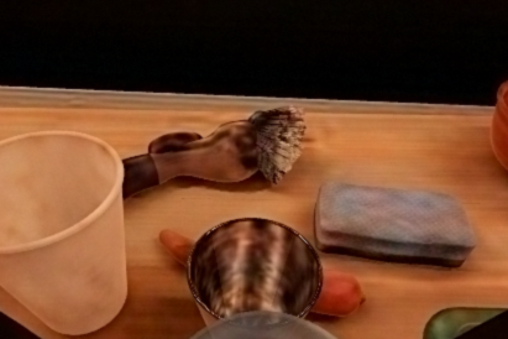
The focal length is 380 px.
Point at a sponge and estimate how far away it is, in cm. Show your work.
Pixel: (399, 229)
Endpoints: (313, 217), (474, 233)
Size in pixels = √((474 - 313)² + (233 - 217)²) = 162 px
Actual size ≈ 11.6 cm
Depth = focal length · actual size / size in pixels = 380 · 11.6 / 162 = 27.2 cm
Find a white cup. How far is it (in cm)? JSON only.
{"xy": [74, 257], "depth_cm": 18.6}
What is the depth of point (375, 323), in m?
0.260
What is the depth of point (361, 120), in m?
0.433
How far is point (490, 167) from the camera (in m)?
0.376
